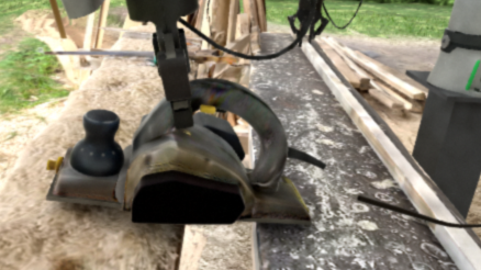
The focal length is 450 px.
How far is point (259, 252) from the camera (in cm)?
52.0
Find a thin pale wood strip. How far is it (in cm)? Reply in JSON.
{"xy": [361, 121], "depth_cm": 87.1}
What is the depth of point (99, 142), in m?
0.517
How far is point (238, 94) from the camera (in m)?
0.518
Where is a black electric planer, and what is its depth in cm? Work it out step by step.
Location: (131, 178)
Edge pixels: (66, 151), (300, 151)
Span in pixels = 300 - 66 = 234 px
Physical span ~ 28.2 cm
Distance = focal length * physical span / span in pixels = 450 * 28.2 / 234 = 54.2 cm
